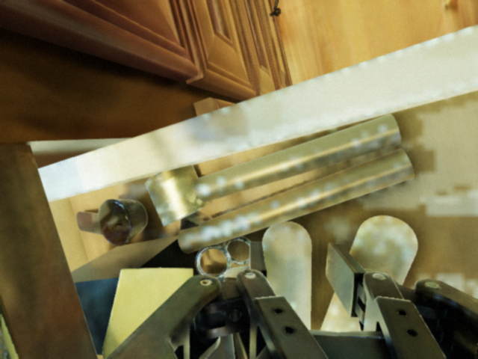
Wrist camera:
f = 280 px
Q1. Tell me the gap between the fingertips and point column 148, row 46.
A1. 14.7 cm

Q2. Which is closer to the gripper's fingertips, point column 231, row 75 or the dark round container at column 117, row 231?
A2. The dark round container at column 117, row 231

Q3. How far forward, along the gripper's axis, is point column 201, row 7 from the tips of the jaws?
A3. 11.9 cm

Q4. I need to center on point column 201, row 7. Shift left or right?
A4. Left

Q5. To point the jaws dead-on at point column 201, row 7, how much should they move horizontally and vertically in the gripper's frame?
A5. Left 6.6 cm / up 18.3 cm

